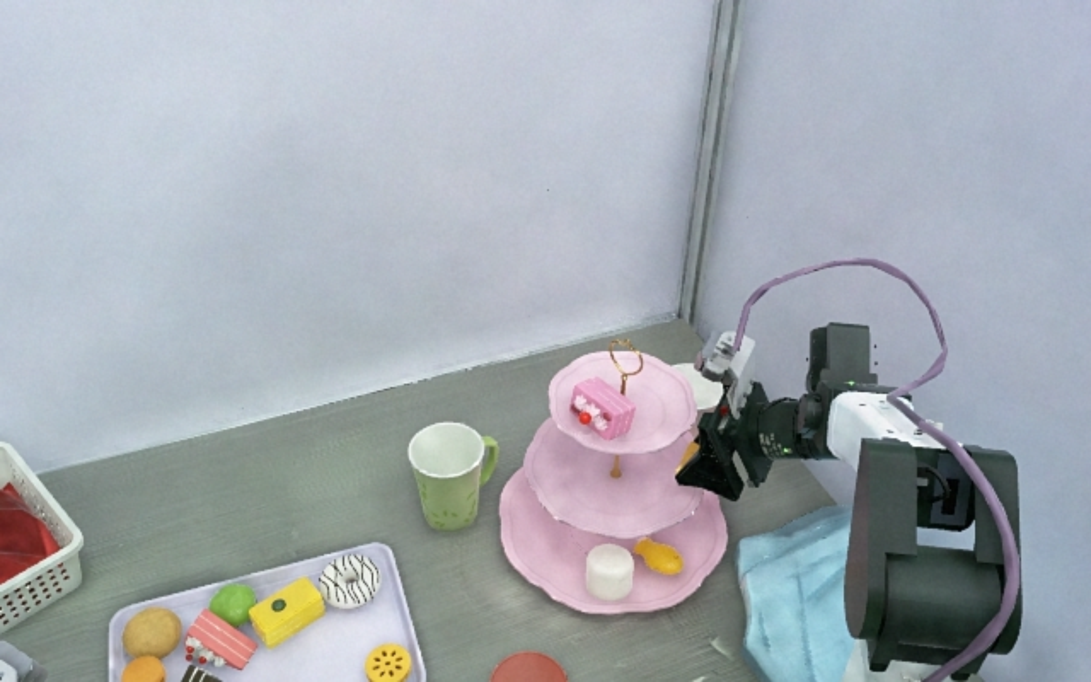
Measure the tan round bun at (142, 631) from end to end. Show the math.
Physical size ~ 5.7 cm
Endpoints: (123, 630), (180, 634)
Size in pixels = sqrt((180 - 123)**2 + (634 - 630)**2) = 57 px
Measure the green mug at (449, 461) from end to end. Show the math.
Physical size ~ 12.3 cm
Endpoints: (427, 519), (464, 424)
Size in pixels = sqrt((464 - 427)**2 + (519 - 424)**2) = 102 px
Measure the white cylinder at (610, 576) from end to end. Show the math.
Physical size ~ 6.2 cm
Endpoints: (610, 544), (610, 601)
Size in pixels = 601 - 544 = 57 px
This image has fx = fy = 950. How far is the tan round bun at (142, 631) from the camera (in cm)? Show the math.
Depth = focal length * physical size / size in pixels = 950 * 5.7 / 57 = 95.0 cm
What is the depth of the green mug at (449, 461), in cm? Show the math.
Depth = focal length * physical size / size in pixels = 950 * 12.3 / 102 = 114.6 cm
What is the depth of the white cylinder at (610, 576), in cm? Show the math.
Depth = focal length * physical size / size in pixels = 950 * 6.2 / 57 = 103.3 cm
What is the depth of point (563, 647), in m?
1.02
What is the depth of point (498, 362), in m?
1.40
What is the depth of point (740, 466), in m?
1.22
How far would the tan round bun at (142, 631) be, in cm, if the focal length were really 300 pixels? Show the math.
Depth = focal length * physical size / size in pixels = 300 * 5.7 / 57 = 30.0 cm
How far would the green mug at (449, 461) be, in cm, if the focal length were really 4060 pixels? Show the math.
Depth = focal length * physical size / size in pixels = 4060 * 12.3 / 102 = 489.6 cm
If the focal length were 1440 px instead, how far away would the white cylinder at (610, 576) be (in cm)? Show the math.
Depth = focal length * physical size / size in pixels = 1440 * 6.2 / 57 = 156.6 cm
